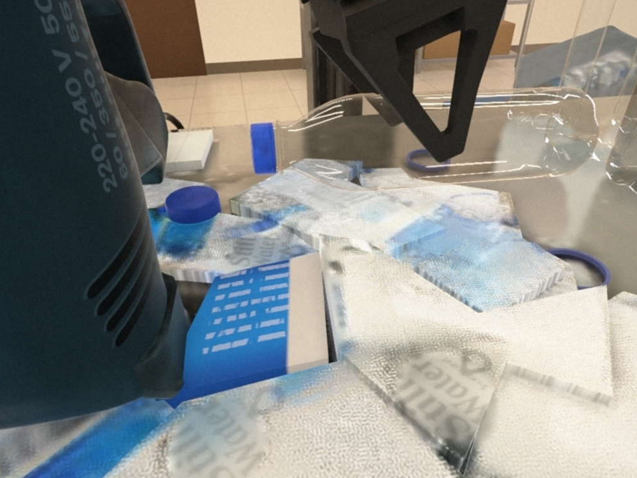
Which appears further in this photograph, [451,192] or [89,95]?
[451,192]

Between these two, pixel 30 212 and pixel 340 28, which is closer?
pixel 30 212

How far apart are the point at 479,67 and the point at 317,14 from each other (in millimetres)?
84

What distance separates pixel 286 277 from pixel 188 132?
0.202 meters

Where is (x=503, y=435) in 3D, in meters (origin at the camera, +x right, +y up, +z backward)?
(0.055, -0.058, -0.126)

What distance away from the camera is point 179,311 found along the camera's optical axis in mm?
158

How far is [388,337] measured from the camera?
15.2 cm

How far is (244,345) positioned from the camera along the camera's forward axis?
6.23 inches

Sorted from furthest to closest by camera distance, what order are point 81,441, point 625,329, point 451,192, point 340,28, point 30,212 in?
point 451,192, point 340,28, point 625,329, point 81,441, point 30,212

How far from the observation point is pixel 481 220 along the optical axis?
229mm

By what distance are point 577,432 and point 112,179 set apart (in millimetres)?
149

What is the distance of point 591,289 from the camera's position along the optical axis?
0.169m

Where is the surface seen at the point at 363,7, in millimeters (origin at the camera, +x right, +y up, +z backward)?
(17, 88, -162)

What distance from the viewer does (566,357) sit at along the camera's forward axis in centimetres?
14.3

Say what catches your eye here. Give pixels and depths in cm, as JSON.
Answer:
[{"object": "blue cap ring", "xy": [587, 258], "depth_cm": 20.6}, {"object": "loose blue cap", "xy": [198, 200], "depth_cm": 23.5}]

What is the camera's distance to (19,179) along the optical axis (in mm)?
89

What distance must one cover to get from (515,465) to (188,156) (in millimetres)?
265

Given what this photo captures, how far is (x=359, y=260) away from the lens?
18.6 centimetres
